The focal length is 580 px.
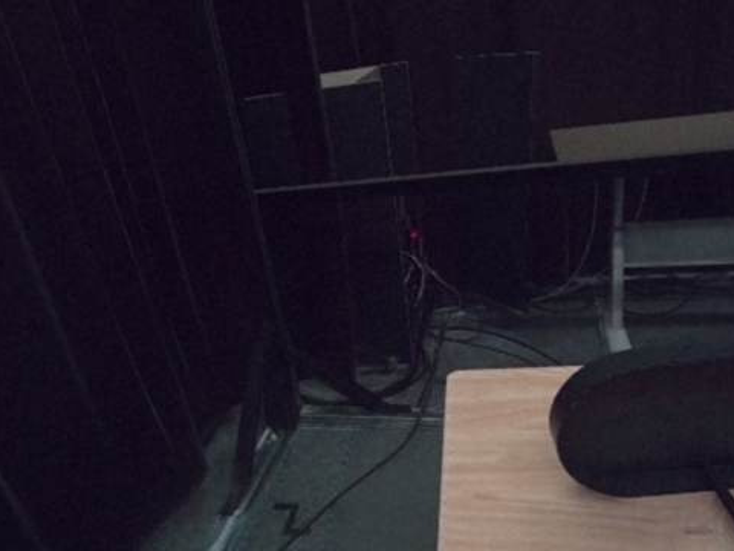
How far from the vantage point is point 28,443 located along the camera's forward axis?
3.826ft

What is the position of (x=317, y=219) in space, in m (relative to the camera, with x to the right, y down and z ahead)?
(-0.151, -0.169, 1.767)

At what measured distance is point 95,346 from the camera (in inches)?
52.26

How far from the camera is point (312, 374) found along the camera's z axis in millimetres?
1694

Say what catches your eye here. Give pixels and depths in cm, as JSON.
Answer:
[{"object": "black stand", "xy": [699, 424], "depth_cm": 57.1}]

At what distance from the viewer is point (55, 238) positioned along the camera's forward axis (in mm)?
1223

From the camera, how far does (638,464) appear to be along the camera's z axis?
1.949ft

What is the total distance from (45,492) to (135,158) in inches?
32.67

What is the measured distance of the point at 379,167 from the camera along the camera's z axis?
1677 mm

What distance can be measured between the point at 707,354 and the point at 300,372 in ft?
5.282

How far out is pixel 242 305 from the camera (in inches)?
73.12

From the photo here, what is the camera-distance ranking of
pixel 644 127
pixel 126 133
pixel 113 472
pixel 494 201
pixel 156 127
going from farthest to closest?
pixel 494 201 > pixel 644 127 > pixel 156 127 > pixel 126 133 > pixel 113 472

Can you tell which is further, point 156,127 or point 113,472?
point 156,127

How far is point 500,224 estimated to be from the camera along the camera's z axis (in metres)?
2.093

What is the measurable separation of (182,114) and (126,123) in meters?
0.176

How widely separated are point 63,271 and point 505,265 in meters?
1.457

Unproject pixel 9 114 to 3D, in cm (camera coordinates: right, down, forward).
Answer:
(-69.1, -31.2, 112.1)

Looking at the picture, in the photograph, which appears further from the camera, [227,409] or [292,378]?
[227,409]
